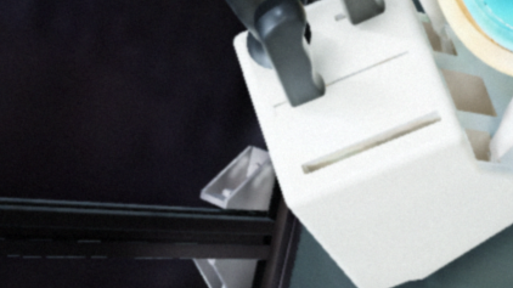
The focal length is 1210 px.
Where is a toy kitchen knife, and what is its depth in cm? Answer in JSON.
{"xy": [288, 28], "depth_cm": 37.8}
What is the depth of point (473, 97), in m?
0.49
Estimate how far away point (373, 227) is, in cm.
45.9
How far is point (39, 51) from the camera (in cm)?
50.4
